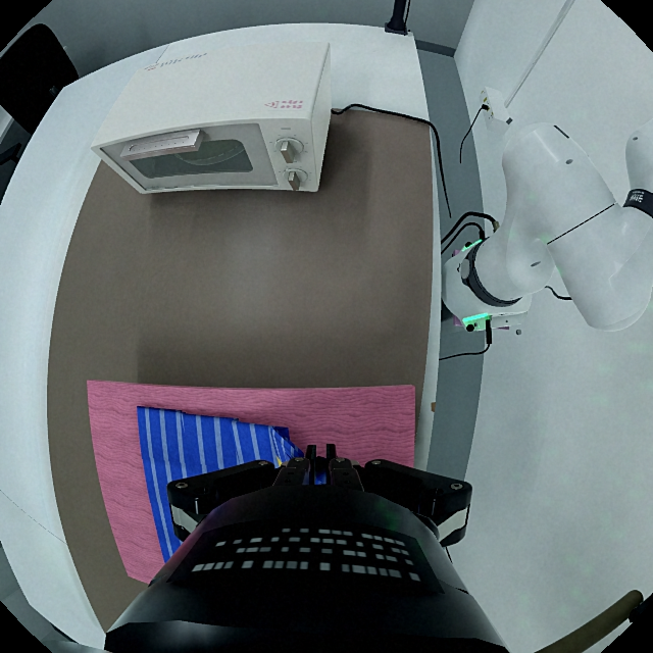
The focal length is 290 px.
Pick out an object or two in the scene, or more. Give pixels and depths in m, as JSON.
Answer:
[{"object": "white toaster oven", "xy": [265, 97], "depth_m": 0.287}]

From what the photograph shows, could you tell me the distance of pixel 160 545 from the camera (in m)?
0.31

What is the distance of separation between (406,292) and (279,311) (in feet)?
0.68

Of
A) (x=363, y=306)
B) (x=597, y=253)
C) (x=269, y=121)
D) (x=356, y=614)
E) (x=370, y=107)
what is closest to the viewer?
(x=356, y=614)

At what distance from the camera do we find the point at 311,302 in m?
0.46

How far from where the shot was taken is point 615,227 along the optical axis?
6.76 inches

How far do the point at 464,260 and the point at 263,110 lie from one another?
386 mm

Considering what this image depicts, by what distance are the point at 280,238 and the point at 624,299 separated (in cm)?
48.9

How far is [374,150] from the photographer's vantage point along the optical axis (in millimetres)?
488

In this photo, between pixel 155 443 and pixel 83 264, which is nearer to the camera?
pixel 155 443

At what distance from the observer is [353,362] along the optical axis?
0.45 metres

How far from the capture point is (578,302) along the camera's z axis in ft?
0.79

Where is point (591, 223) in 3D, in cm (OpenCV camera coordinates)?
(25.5, -9.9, 18.9)

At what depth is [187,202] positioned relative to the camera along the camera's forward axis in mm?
487

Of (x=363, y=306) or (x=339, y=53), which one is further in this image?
(x=339, y=53)

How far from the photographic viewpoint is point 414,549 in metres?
0.04

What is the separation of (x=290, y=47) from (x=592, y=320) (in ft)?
1.79

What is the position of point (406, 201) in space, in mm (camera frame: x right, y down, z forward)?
(142, -222, 476)
